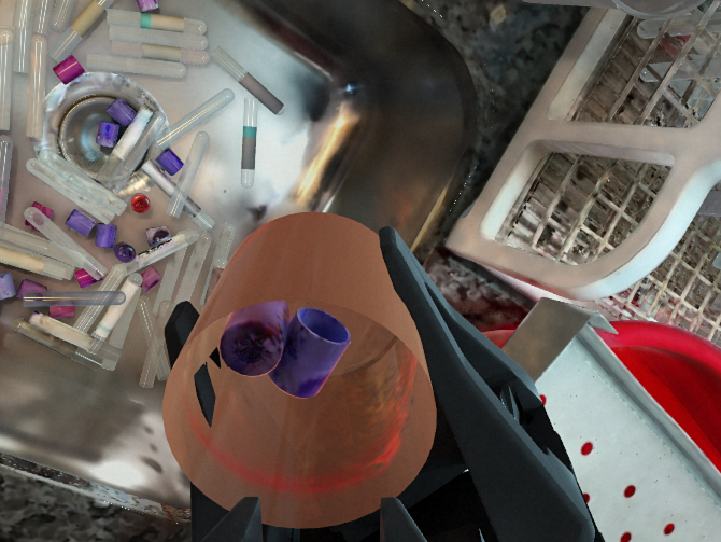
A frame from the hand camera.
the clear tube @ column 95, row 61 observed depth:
57.2 cm
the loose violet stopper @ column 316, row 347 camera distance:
18.0 cm
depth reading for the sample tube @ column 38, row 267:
57.5 cm
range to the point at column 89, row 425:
53.5 cm
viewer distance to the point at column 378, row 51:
58.4 cm
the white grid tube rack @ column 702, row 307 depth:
49.0 cm
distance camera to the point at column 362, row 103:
66.2 cm
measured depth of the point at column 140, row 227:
62.5 cm
